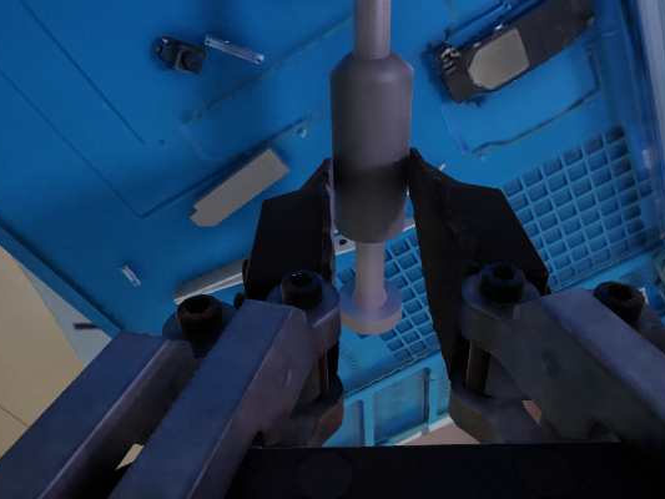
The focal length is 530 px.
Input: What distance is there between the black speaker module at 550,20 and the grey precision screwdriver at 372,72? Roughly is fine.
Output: About 3 in apart.
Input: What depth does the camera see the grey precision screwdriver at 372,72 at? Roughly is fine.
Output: Looks like 4 in.
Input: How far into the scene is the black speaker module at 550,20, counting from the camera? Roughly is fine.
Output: Depth: 6 in.
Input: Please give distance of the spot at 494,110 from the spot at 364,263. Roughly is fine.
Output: I get 3 in.
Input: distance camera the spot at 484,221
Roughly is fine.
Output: 3 in.
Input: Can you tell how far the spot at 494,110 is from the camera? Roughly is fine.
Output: I'd estimate 7 in.
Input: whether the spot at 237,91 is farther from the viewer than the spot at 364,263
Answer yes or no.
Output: Yes
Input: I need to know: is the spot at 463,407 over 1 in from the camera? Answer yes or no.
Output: Yes
